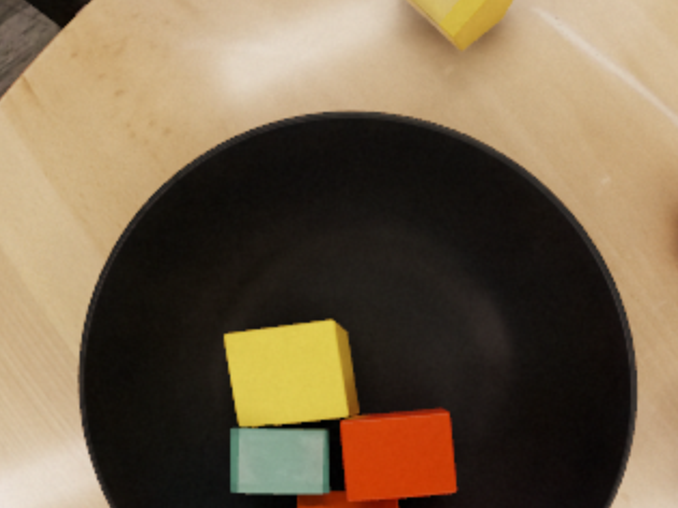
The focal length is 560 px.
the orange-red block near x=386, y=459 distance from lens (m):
0.171
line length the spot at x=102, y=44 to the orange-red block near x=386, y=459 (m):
0.224
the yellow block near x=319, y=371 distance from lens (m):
0.182
